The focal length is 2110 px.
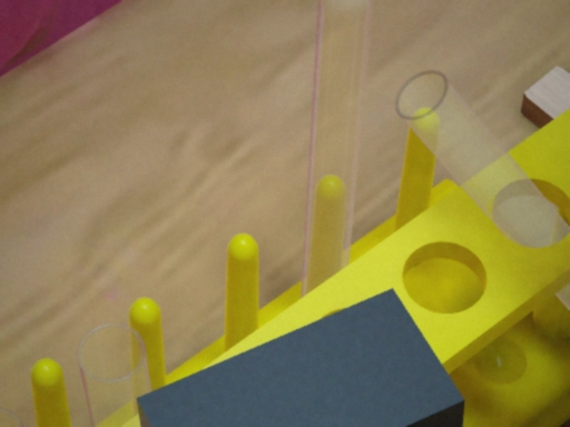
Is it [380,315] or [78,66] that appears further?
[78,66]

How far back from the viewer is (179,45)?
70.7cm

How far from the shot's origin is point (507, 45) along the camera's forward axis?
2.332 ft

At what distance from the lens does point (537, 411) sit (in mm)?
626

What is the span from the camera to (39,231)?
665mm

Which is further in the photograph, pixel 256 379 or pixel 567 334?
pixel 567 334

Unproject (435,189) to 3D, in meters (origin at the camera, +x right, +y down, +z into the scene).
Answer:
(0.048, -0.008, 0.671)

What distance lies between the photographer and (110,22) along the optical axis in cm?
71.2

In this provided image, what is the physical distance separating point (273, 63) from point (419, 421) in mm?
410

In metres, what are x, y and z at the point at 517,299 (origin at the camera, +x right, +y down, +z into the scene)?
(0.061, 0.023, 0.552)

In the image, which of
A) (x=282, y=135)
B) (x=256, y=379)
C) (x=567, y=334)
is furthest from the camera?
(x=282, y=135)

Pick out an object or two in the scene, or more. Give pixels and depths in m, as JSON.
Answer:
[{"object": "clear test tube", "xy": [488, 178], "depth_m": 0.546}]

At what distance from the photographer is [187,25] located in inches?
28.04

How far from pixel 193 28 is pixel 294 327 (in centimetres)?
19.2

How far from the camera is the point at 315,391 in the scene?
1.001ft

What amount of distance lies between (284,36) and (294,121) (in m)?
0.036

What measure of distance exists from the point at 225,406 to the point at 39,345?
0.345m

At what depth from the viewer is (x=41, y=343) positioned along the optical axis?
2.110 ft
